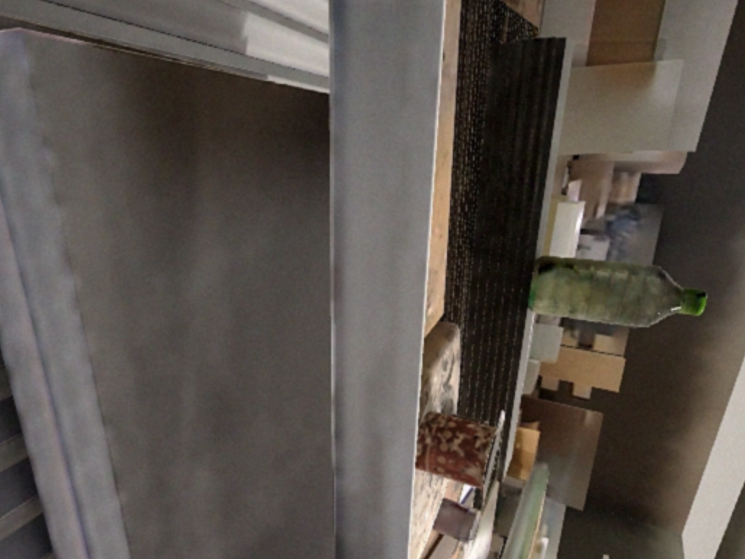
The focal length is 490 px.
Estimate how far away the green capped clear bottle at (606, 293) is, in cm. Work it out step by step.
Actual size ≈ 7.8 cm
Opposite edges: (603, 322), (610, 261)
Apparent size = √((610 − 603)² + (322 − 261)²) = 61 px
Depth = focal length × actual size ÷ apparent size = 490 × 7.8 ÷ 61 = 62.7 cm
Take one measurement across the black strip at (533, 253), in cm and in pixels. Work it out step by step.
Actual size ≈ 64.0 cm
Opposite edges: (501, 482), (565, 37)
Apparent size = √((565 − 501)² + (482 − 37)²) = 450 px
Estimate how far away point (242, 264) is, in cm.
13.1
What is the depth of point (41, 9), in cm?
10.8
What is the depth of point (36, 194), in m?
0.082
